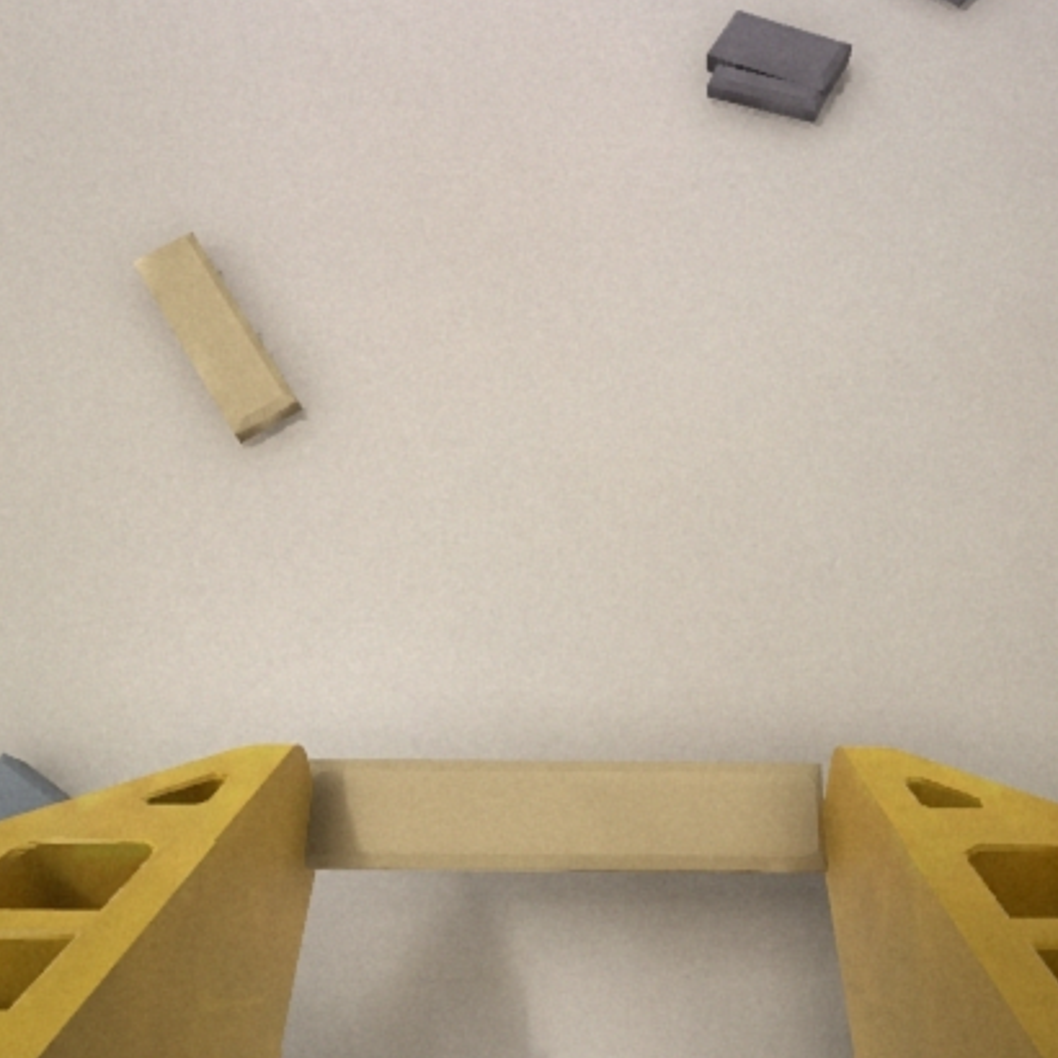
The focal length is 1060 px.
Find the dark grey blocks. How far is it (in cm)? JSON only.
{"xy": [759, 52], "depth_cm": 18.1}
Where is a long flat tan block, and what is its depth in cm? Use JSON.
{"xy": [414, 806], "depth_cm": 10.6}
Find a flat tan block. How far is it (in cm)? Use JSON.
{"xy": [171, 274], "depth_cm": 17.2}
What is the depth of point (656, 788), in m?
0.107
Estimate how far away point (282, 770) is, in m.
0.097
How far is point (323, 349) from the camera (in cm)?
17.0
